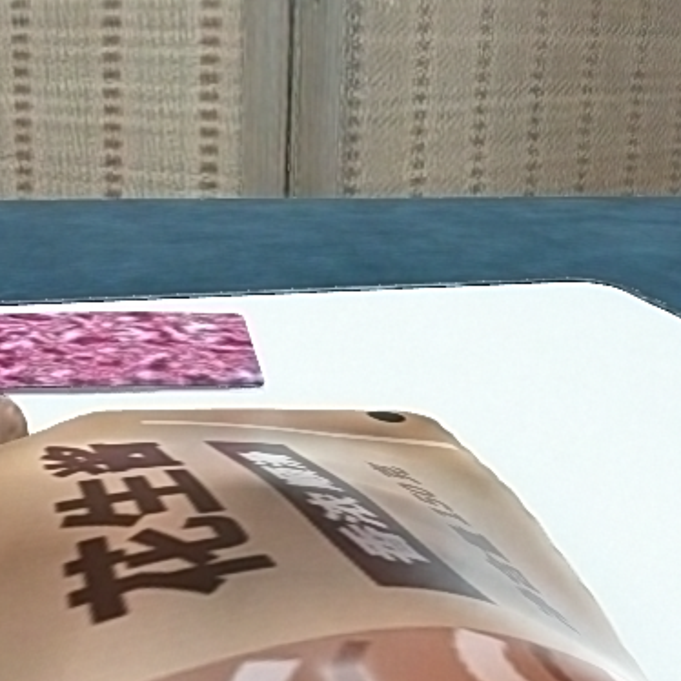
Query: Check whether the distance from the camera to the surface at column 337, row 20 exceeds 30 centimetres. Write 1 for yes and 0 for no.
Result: 1
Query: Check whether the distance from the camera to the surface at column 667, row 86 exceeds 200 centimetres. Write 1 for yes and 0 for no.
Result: 0
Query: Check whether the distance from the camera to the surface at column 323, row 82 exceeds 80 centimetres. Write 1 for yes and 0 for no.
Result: 0
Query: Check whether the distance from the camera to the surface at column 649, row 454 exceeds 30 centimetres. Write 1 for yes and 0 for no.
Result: 0
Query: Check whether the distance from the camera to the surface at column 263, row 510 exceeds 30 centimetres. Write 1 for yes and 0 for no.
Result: 0
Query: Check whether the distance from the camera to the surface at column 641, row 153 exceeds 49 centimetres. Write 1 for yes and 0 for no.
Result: 1
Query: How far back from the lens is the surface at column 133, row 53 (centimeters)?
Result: 60.5
